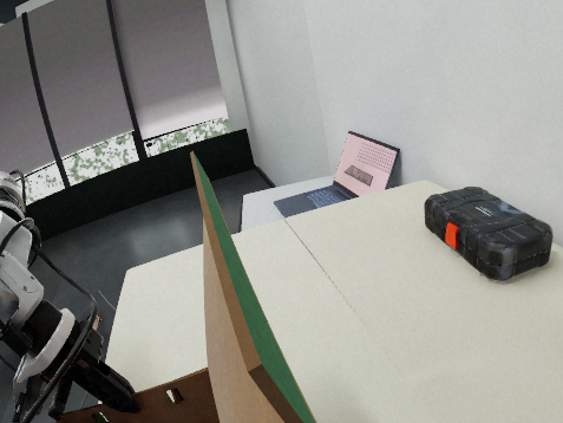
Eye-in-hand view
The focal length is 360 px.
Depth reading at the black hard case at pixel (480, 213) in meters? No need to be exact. ~0.57 m
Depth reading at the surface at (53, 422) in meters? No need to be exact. ~1.32 m
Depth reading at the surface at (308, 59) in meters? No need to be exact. ~1.73 m
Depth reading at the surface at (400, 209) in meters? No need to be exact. ~0.80 m
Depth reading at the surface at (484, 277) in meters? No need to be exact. ~0.50 m
